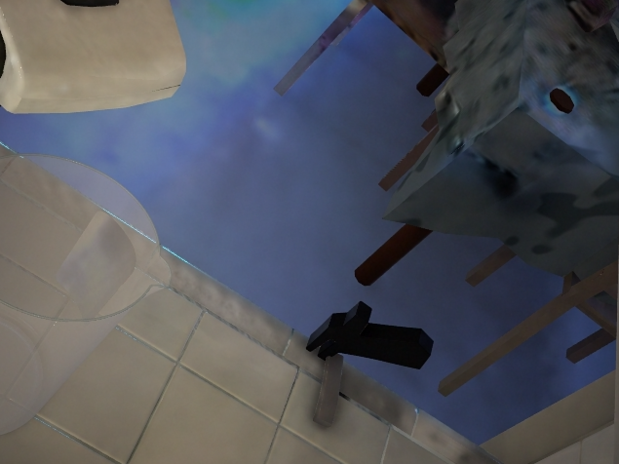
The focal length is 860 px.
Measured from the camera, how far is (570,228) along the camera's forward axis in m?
1.831

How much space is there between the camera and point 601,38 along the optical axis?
6.919ft

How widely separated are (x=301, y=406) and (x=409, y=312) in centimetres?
154.1

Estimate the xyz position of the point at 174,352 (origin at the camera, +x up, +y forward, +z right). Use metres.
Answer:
(-0.109, 0.781, -0.122)

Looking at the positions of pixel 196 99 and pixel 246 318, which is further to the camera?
pixel 196 99

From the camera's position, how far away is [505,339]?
200.7cm

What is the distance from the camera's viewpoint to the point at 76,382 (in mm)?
715

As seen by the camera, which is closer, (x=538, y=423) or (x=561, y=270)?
(x=538, y=423)

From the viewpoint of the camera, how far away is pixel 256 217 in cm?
222.7

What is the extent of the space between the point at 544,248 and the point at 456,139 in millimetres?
304

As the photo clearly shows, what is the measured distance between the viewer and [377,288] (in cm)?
232.2

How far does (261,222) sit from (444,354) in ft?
1.996

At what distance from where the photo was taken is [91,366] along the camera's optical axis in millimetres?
730

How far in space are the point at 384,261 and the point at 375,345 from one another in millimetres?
1399

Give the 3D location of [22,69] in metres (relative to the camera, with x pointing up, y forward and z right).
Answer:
(0.049, 0.260, -0.086)

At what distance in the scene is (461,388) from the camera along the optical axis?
2283 mm

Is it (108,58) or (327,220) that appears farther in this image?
(327,220)
